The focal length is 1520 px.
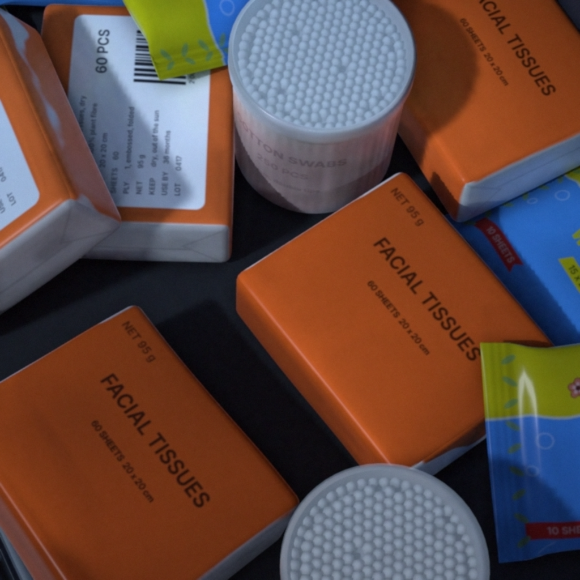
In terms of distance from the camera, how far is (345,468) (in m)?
0.63

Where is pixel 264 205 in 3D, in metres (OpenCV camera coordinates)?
(-0.012, -0.038, 0.680)

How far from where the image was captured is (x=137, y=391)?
60.2cm

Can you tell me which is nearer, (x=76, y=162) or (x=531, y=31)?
(x=76, y=162)

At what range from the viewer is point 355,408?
60.5 centimetres

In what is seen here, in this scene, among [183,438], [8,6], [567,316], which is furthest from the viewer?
[8,6]

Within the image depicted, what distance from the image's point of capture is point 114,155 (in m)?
0.64

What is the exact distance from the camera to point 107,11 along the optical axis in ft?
2.22

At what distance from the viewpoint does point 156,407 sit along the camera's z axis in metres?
0.60

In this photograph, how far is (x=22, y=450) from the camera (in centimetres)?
57.9

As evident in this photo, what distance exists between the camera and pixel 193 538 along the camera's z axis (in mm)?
577

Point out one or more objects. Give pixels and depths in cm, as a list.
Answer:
- white swab tub (274, 65): 61.6 cm
- orange tissue pack (417, 312): 62.2 cm

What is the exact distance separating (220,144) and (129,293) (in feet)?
0.25

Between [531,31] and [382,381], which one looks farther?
[531,31]

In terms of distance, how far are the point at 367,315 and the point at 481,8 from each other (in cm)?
15.8

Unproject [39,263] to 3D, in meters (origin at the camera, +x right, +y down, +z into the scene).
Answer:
(-0.101, -0.011, 0.609)

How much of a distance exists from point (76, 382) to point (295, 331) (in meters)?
0.09
